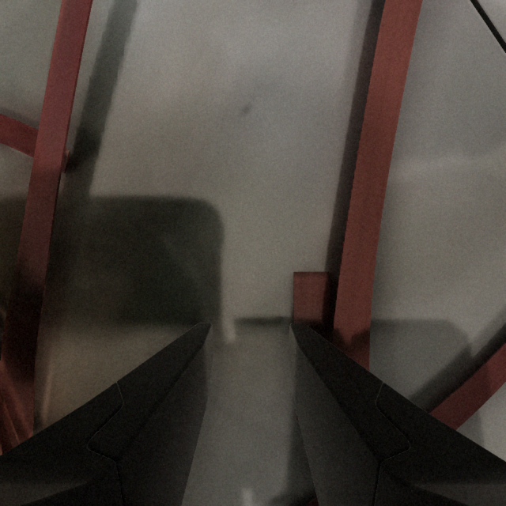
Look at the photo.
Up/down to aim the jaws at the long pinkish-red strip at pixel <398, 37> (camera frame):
up
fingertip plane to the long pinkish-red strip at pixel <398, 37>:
0.03 meters
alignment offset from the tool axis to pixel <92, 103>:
left by 0.06 meters, then up by 0.07 meters
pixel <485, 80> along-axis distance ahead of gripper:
0.04 meters
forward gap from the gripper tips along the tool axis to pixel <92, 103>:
0.04 meters
